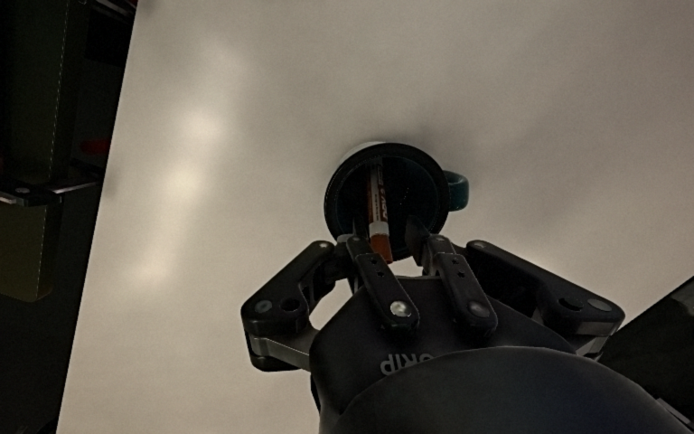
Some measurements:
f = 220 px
claw tip to the marker at (378,206) distance	3.2 centimeters
gripper-frame vertical shift to the spot at (141,89)	up by 10.7 centimeters
the spot at (141,89) lateral side relative to the gripper	left
